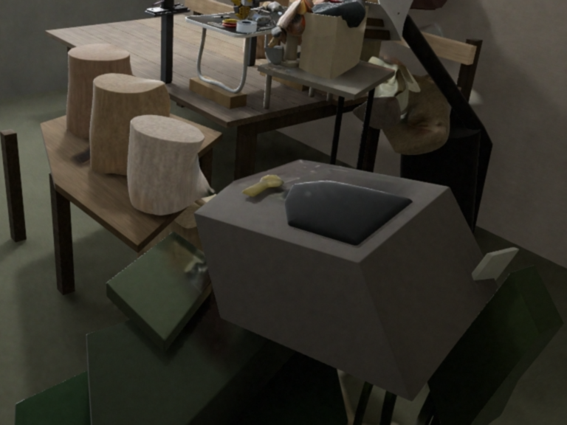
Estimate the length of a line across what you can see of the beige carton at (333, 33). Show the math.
Physical span ≈ 29.9 cm
Endpoints: (329, 79), (336, 3)
Span in pixels = √((336 - 329)² + (79 - 3)²) = 76 px
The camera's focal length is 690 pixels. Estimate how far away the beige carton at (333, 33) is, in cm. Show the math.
Depth = focal length × physical span / span in pixels = 690 × 29.9 / 76 = 271.5 cm
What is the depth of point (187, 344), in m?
1.76
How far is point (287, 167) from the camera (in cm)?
220.4
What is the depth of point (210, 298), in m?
1.94
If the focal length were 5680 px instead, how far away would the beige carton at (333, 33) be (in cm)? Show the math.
Depth = focal length × physical span / span in pixels = 5680 × 29.9 / 76 = 2234.6 cm
